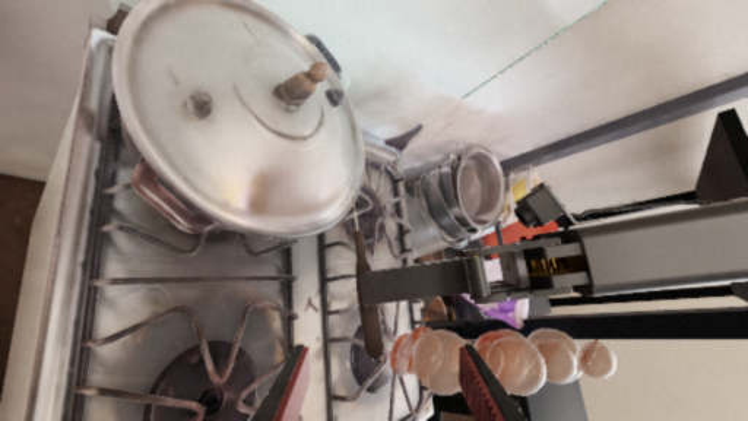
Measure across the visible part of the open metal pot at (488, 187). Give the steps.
True span: about 23.0 cm
Opposite edges: (469, 150), (489, 227)
Span in pixels = sqrt((489 - 469)^2 + (227 - 150)^2) = 80 px
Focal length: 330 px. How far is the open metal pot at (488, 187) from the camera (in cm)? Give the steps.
Depth = focal length * true span / span in pixels = 330 * 23.0 / 80 = 94.9 cm
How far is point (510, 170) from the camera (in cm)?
101.7
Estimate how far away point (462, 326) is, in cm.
98.0
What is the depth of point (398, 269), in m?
0.23
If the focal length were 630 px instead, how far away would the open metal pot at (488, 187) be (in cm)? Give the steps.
Depth = focal length * true span / span in pixels = 630 * 23.0 / 80 = 181.1 cm
